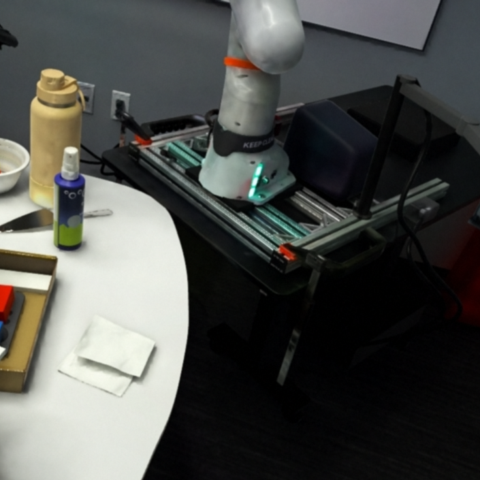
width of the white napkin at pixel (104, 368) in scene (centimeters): 10.3
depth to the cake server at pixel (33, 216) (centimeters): 116.2
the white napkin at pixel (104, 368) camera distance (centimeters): 91.9
